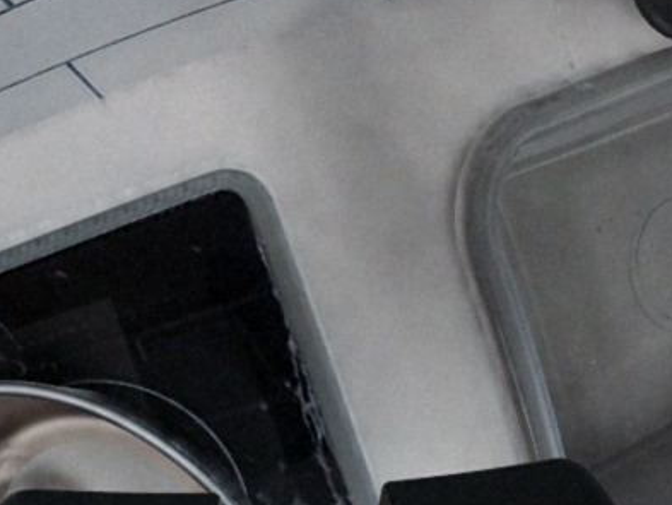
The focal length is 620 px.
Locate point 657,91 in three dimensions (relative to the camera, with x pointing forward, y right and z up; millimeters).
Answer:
(202, 120, 56)

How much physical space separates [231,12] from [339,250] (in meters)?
0.08

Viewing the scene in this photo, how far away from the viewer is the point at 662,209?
0.27m

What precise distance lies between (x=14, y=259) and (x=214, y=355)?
0.07 m

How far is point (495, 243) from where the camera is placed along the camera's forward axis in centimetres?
18.8

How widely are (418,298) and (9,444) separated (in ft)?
0.43

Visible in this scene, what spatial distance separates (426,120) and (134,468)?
5.42 inches

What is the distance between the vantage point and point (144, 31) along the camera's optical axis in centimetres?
15.0

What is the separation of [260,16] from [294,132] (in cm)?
3.8

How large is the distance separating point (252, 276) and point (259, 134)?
44 millimetres

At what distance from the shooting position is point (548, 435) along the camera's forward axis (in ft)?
0.62

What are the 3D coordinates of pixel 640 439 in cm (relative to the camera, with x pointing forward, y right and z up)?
(26.5, 14.8, -8.9)

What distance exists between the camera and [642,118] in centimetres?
26.8

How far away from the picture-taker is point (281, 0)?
0.17 meters

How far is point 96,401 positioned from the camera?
0.11m

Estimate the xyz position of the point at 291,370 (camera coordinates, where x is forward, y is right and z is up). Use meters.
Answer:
(0.183, -0.013, -0.035)

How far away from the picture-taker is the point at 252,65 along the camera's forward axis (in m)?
0.19

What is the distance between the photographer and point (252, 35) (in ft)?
0.60
